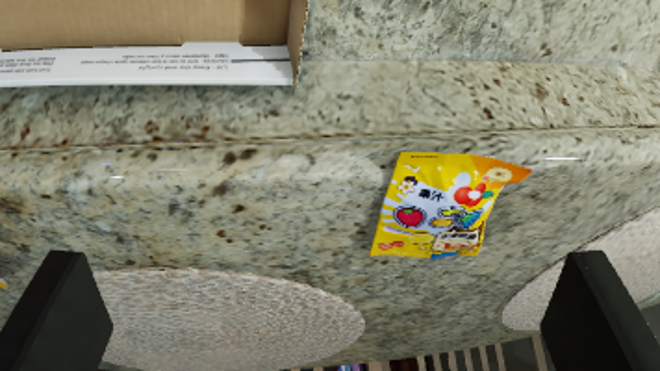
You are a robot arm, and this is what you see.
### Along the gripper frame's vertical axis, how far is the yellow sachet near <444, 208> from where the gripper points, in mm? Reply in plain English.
The up/down offset of the yellow sachet near <444, 208> from the tool axis, in the end effector's frame, is 115 millimetres down.

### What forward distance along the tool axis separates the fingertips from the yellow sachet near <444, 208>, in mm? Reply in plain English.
For the fingertips to be even with the yellow sachet near <444, 208>, the arm must advance 174 millimetres.

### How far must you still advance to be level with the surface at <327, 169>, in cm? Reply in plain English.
Along where the gripper points, the separation between its tips and the surface at <327, 169> is 18.0 centimetres.

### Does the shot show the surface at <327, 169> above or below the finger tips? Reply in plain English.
In the shot, the surface at <327, 169> is above the finger tips.

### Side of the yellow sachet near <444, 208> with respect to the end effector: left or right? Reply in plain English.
To line up with the yellow sachet near <444, 208>, the gripper must shift right.

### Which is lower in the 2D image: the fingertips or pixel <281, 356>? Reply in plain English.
In the 2D image, pixel <281, 356> appears lower than the fingertips.

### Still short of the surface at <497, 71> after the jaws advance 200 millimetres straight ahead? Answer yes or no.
yes

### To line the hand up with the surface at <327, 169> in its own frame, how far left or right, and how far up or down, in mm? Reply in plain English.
In the tool frame, pointing the fingers straight at the surface at <327, 169> calls for a shift of 1 millimetre left and 89 millimetres down.

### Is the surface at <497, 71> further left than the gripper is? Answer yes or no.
no

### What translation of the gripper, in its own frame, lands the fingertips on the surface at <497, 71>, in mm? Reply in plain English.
Measured from the fingertips in the gripper frame, the surface at <497, 71> lies 140 millimetres right, 62 millimetres down and 292 millimetres forward.

